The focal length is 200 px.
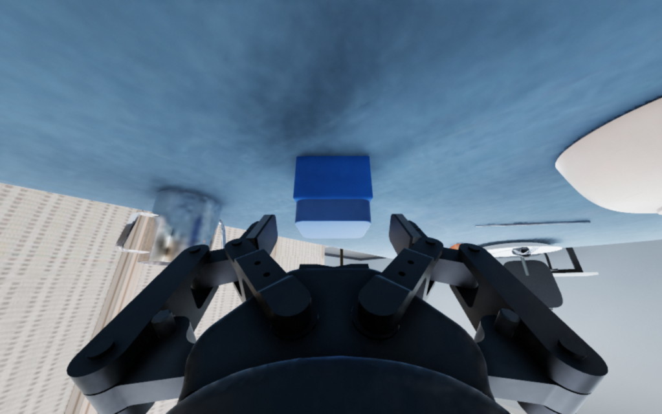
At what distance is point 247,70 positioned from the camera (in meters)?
0.102

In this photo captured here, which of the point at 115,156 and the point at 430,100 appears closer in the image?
the point at 430,100

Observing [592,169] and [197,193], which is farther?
[197,193]

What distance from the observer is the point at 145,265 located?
28.44 inches

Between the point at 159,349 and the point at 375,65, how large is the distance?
0.467 feet

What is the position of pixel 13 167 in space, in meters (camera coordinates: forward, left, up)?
(0.184, 0.296, 0.037)

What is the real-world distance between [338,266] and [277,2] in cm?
11.0

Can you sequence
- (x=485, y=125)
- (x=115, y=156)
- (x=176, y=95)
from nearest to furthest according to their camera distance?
(x=176, y=95) → (x=485, y=125) → (x=115, y=156)

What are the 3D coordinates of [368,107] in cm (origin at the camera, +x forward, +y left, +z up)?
(12.3, -2.3, 6.2)

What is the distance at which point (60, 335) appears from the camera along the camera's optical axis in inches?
21.14

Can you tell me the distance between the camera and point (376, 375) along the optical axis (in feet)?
0.083

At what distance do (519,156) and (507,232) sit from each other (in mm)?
344

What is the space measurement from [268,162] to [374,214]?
19.0cm

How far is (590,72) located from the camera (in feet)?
0.336

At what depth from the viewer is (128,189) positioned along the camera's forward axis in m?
0.228

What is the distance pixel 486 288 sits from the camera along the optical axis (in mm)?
76

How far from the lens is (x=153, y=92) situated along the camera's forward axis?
114 millimetres
